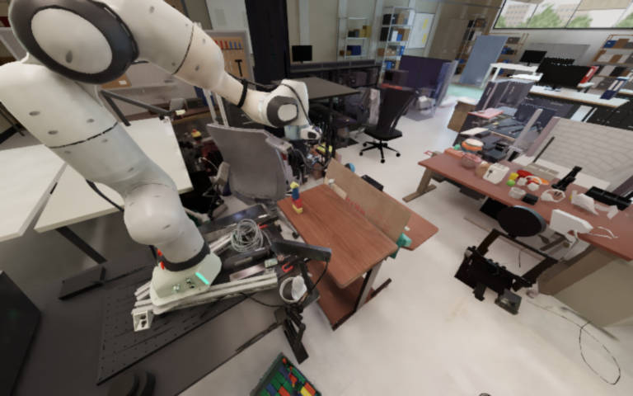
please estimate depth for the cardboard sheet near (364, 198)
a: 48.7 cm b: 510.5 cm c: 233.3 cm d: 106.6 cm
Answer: d
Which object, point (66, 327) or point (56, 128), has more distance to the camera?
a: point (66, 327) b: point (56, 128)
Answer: a
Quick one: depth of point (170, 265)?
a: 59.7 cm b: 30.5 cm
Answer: a
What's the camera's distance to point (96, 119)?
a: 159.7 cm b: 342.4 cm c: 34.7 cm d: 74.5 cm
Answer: c
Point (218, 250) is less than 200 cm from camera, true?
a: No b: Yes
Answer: b
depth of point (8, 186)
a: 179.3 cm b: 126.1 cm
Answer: b
